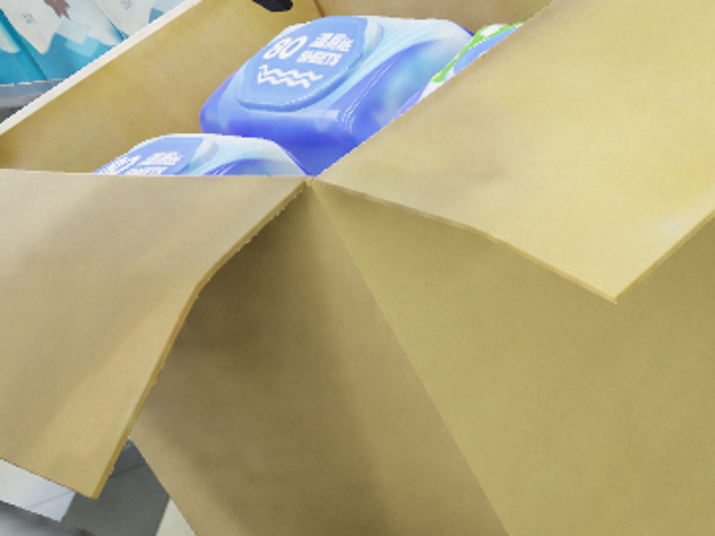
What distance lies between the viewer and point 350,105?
2.486ft

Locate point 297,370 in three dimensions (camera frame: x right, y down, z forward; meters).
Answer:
(-0.025, 0.042, 0.601)

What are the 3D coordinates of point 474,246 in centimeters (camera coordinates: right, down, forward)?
(4.2, -0.8, 52.8)

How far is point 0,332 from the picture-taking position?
0.575 m

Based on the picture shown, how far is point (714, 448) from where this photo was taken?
1.983ft

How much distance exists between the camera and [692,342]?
1.943 ft

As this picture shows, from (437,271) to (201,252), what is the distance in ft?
0.284

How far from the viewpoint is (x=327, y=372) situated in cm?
57.9

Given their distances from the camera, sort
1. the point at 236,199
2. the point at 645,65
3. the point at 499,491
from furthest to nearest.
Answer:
1. the point at 499,491
2. the point at 236,199
3. the point at 645,65

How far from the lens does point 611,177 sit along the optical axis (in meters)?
0.434

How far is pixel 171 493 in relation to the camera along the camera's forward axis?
35.25 inches

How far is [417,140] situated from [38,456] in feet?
0.549

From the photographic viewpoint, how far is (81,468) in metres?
0.472

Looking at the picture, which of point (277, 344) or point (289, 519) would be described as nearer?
point (277, 344)

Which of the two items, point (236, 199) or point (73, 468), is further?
point (236, 199)

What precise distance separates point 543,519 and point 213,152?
27.9 cm

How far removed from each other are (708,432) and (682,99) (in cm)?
19.7

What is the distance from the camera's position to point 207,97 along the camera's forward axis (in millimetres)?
898

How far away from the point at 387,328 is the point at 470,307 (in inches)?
1.35

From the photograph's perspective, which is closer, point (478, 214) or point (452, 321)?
point (478, 214)

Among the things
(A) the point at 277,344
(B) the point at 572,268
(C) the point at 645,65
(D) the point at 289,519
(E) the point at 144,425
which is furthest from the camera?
(E) the point at 144,425

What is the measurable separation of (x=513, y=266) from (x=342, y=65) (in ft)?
0.914

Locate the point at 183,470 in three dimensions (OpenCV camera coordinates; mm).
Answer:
(-99, 116, 838)
